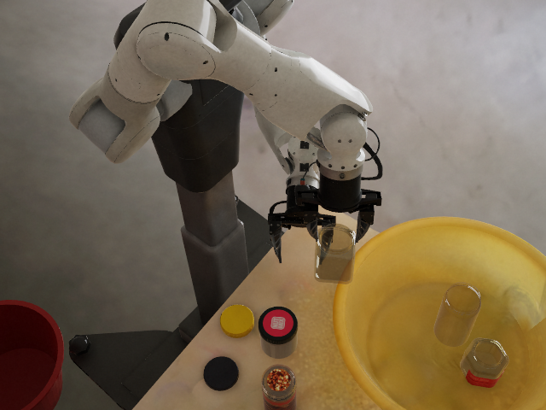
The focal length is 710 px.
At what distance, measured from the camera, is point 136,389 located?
6.946 feet

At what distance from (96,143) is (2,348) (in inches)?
51.61

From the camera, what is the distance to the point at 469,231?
1502mm

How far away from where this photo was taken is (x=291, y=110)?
106.4 cm

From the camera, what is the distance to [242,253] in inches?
72.78

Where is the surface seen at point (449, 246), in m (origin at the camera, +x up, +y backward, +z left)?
(-0.089, -1.530, -0.377)

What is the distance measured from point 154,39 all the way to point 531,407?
0.935 meters

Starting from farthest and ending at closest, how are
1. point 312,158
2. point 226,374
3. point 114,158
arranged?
point 312,158, point 226,374, point 114,158

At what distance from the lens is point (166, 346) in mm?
2198

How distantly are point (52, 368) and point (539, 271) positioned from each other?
1.502m

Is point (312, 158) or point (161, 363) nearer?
point (312, 158)

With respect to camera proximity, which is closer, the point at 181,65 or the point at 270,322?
the point at 181,65

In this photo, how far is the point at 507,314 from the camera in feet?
4.995

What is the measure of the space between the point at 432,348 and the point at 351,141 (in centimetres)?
58.2

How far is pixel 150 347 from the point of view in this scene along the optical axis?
7.224 feet

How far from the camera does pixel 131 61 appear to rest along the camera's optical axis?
100.9 centimetres

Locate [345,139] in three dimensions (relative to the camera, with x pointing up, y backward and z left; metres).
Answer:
(0.101, -1.109, -0.113)
